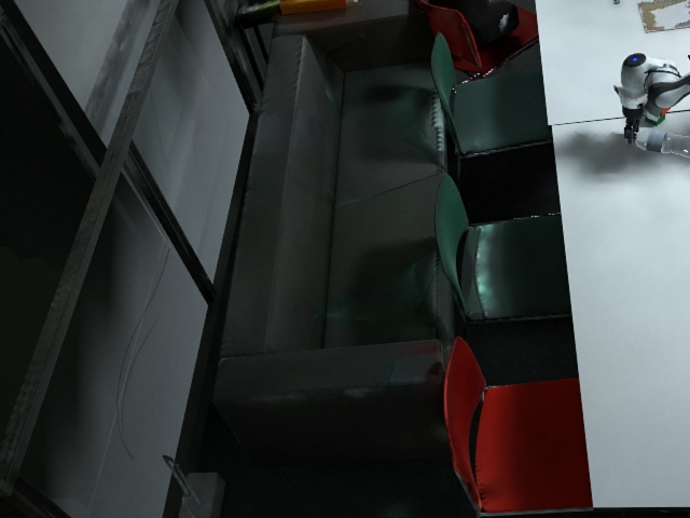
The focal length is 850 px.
Estimate the distance from the camera to the green chair located at (x=491, y=286). Use centimeters. -> 313 cm from the camera.
Given the point at (x=248, y=493) and the red chair located at (x=510, y=479), return the one closer to the camera. -> That would be the red chair located at (x=510, y=479).
Is the point at (x=412, y=269) or the point at (x=494, y=217) the nearer one? -> Should be the point at (x=412, y=269).
In this image, is the clear plastic bottle located at (x=676, y=144) over 100 cm away from the camera? -> Yep.
Can you tell me whether the point at (x=535, y=117) or the point at (x=577, y=248) is closer to the camera? -> That's the point at (x=577, y=248).
please estimate depth for the point at (x=383, y=145)
Use centimeters. -> 382 cm from the camera.
Quick one: depth of the point at (x=113, y=188) in centimeters? -> Estimated at 296 cm.
